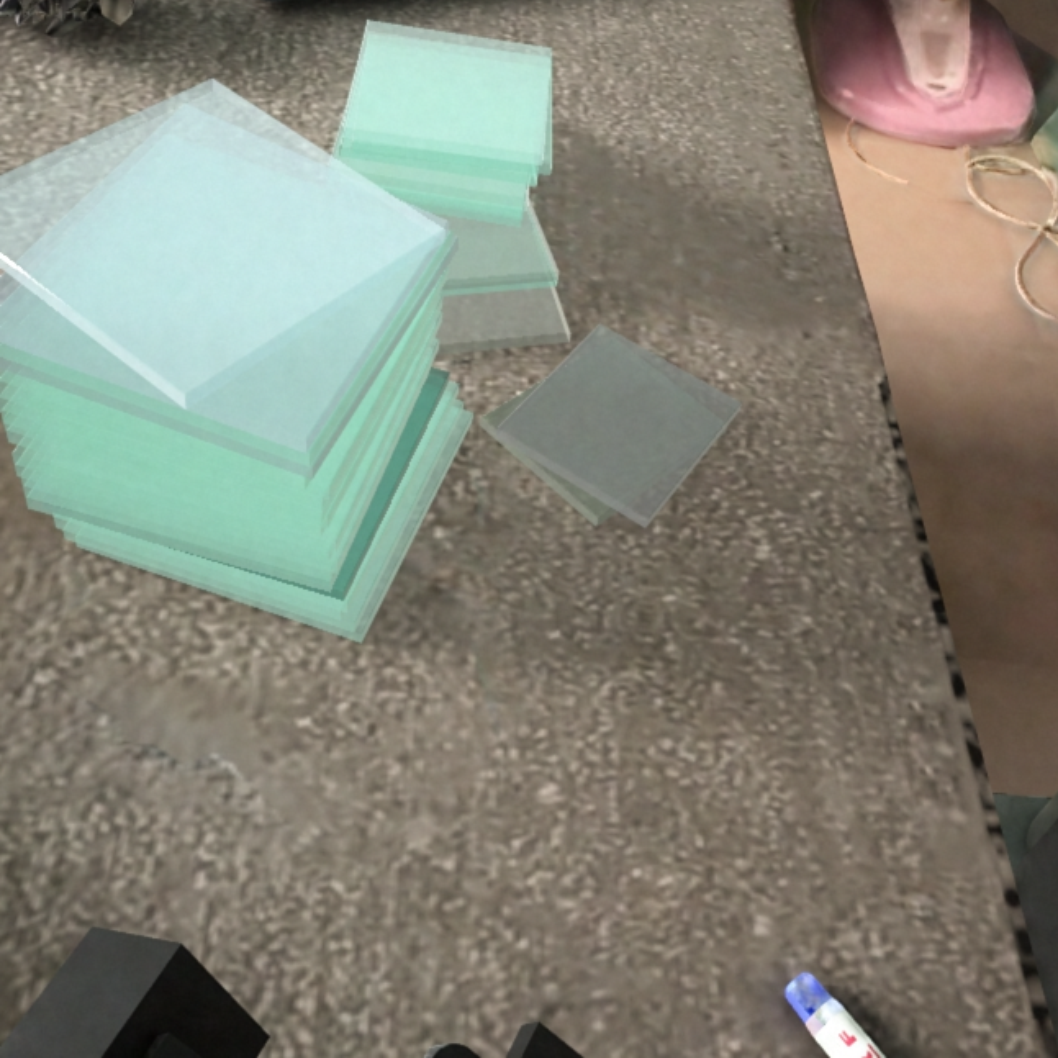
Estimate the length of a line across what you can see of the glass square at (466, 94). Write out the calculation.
Real size ≈ 7.0 cm
Endpoints: (354, 78), (546, 106)
Size in the image = √((546 - 354)² + (106 - 78)²) = 194 px
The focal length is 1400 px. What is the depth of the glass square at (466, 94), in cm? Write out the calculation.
Depth = focal length · real size / size in the image = 1400 · 7.0 / 194 = 50.5 cm
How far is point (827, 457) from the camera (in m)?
0.503
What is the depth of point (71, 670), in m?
0.397
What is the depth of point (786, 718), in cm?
42.7
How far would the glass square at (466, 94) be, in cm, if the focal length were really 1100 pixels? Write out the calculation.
Depth = focal length · real size / size in the image = 1100 · 7.0 / 194 = 39.7 cm
